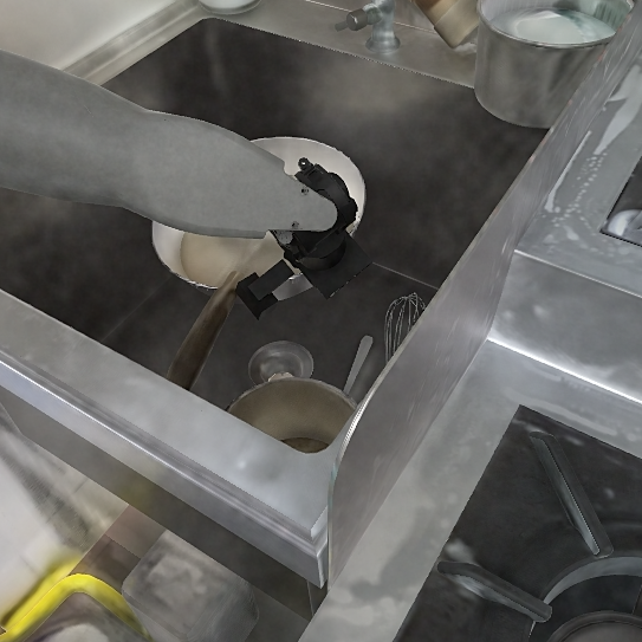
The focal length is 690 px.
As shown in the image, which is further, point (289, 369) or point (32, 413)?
point (289, 369)

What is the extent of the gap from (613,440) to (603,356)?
0.07m

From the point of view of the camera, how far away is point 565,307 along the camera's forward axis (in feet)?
1.75

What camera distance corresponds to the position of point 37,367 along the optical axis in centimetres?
55.9

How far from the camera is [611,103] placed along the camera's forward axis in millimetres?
653

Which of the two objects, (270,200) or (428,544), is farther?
(270,200)

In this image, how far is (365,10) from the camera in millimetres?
837

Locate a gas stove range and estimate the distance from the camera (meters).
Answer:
[514,341], 0.587 meters

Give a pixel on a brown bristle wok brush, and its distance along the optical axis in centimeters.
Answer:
(452, 21), 81.8 centimeters

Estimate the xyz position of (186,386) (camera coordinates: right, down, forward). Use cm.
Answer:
(-14.1, 6.8, 72.1)

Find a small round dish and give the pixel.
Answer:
[266,358]

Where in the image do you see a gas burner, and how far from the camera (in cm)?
(527, 498), 50.3 cm

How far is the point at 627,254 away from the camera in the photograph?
1.703ft

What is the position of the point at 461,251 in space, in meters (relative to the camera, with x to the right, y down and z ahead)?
(0.202, -0.100, 0.990)

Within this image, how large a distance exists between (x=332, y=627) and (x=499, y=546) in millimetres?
128

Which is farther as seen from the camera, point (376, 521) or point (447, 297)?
point (376, 521)

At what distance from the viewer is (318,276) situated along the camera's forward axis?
751mm

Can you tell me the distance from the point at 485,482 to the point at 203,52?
0.75m

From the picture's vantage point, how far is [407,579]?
0.47 meters

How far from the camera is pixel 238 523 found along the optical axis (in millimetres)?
471

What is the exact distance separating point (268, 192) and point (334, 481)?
0.993 feet
